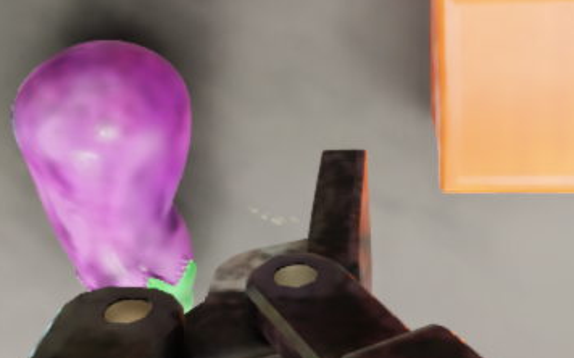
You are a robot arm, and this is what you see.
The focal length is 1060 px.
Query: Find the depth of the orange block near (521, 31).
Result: It's about 208 mm away.
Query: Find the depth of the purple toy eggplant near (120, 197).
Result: It's about 244 mm away.
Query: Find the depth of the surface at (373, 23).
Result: It's about 257 mm away.
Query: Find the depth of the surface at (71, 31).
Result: It's about 265 mm away.
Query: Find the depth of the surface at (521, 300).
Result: It's about 285 mm away.
